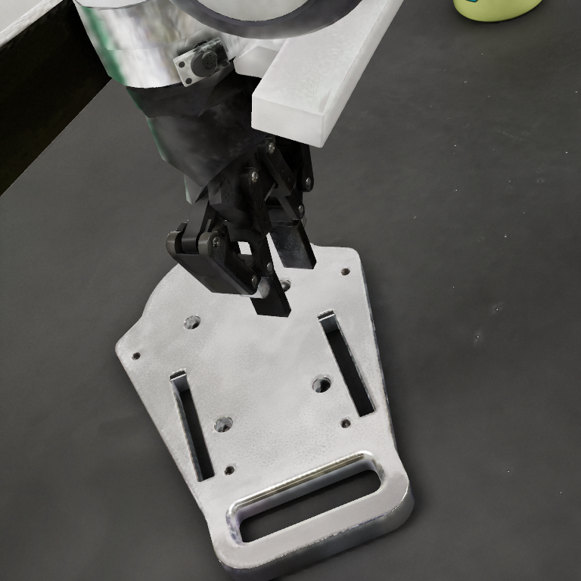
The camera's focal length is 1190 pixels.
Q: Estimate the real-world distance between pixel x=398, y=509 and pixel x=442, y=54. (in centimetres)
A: About 45.9 cm
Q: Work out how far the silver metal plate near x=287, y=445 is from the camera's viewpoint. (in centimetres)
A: About 76.6 cm
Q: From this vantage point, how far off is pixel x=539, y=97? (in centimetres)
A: About 95.4 cm
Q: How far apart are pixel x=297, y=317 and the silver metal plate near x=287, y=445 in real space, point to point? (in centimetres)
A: About 10.9 cm
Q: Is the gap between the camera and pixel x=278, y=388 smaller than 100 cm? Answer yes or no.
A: Yes
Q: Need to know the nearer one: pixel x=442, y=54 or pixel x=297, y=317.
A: Pixel x=297, y=317
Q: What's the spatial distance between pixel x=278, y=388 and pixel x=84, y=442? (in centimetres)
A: About 14.9 cm
